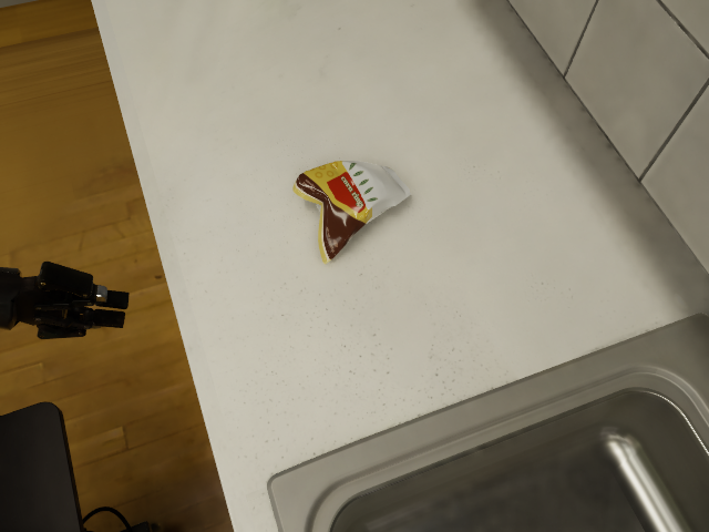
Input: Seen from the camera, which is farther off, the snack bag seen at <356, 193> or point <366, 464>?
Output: the snack bag seen at <356, 193>
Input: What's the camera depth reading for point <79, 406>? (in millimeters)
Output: roughly 1551 millimetres
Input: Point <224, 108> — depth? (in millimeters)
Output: roughly 903 millimetres
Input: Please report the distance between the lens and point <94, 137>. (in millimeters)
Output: roughly 1960 millimetres
